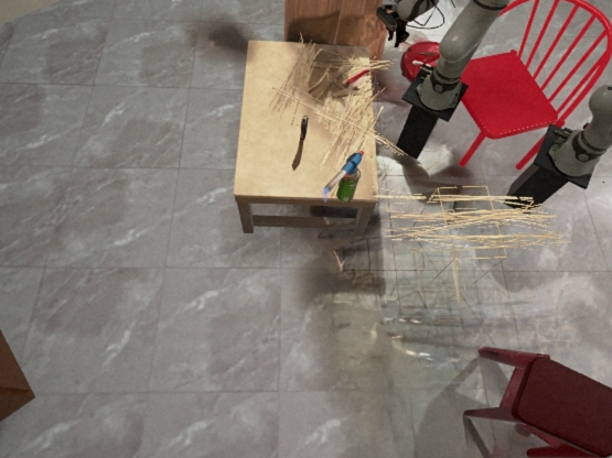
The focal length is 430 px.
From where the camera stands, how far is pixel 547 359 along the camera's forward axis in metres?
1.406

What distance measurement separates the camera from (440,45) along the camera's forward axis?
149.7 centimetres

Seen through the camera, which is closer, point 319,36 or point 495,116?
point 495,116

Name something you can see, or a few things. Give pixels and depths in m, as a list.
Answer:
- blowtorch (346, 181): 1.478 m
- dark red plastic stool (589, 422): 1.334 m

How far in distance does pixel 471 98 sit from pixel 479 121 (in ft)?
0.409

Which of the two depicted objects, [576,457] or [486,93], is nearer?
[576,457]

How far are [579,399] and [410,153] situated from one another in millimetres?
1297

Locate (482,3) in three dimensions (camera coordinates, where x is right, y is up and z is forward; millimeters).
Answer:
(573, 732, 1351)

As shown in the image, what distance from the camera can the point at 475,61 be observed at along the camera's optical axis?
197.6 centimetres

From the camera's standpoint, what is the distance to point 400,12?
159.0 cm

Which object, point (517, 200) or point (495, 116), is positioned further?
point (517, 200)

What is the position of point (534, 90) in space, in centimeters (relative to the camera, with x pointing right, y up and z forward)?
(104.8, 63.5, 191.8)

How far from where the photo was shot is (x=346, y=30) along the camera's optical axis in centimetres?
200.6

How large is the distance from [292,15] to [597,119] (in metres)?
1.354

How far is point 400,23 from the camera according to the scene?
1.765 metres

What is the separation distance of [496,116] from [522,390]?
1.133 metres

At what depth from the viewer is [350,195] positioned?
157.5 centimetres

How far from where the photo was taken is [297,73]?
73.31 inches
